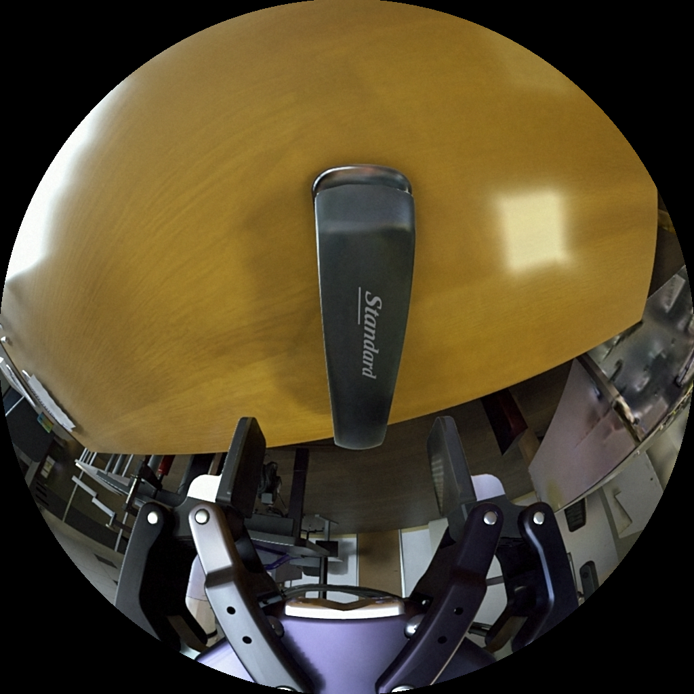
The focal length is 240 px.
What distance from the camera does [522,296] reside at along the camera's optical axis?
0.123 m

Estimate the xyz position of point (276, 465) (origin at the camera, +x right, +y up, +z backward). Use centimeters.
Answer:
(-18.1, -30.8, -55.1)

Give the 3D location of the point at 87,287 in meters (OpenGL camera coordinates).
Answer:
(-0.229, 0.053, -0.117)

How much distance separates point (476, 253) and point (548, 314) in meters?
0.082

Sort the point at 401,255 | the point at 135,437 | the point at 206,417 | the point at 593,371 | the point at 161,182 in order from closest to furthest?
the point at 401,255 → the point at 161,182 → the point at 206,417 → the point at 135,437 → the point at 593,371

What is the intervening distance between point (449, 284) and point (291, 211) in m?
0.092

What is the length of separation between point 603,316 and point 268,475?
651mm

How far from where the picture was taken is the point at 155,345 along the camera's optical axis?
0.154m

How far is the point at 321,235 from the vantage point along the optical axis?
0.204ft

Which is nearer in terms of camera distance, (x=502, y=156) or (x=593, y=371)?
(x=502, y=156)

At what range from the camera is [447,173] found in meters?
0.087

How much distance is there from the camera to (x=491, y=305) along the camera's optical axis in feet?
0.423

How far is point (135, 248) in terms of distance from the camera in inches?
4.15

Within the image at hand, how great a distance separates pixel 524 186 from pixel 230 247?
16.4 cm

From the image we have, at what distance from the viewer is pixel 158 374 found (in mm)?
175

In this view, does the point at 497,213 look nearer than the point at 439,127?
No

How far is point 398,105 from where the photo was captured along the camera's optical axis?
2.65 inches
